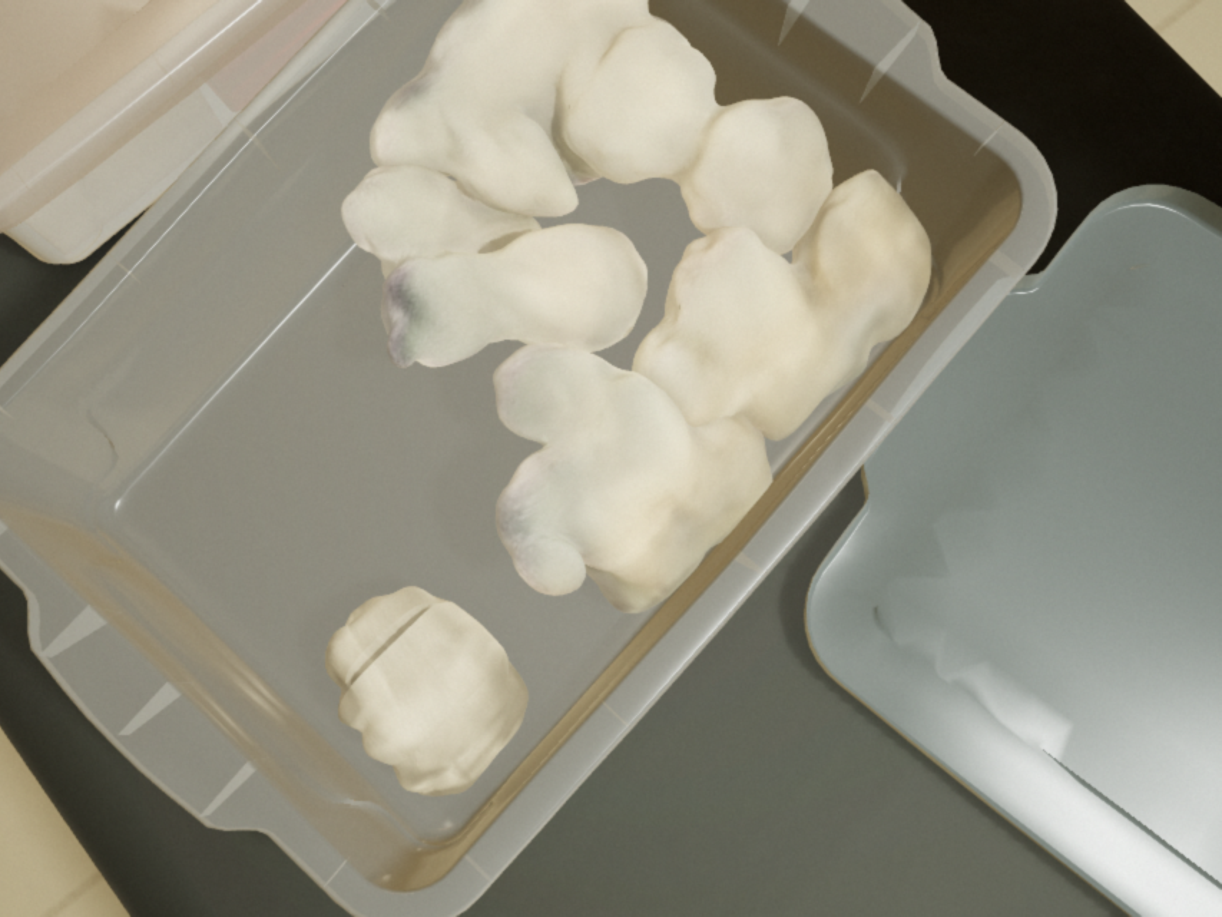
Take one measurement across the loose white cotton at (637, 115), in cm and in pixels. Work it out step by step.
Real size ≈ 17.9 cm
Edge pixels: (409, 81), (827, 144)
Apparent size = √((827 − 409)² + (144 − 81)²) = 423 px
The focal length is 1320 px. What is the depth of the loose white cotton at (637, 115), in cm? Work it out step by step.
Distance = focal length × real size ÷ apparent size = 1320 × 17.9 ÷ 423 = 55.9 cm
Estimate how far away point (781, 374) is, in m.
0.549
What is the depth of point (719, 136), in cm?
55.5
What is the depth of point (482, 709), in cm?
54.9
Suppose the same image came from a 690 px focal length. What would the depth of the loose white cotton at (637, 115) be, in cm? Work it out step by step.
Distance = focal length × real size ÷ apparent size = 690 × 17.9 ÷ 423 = 29.2 cm
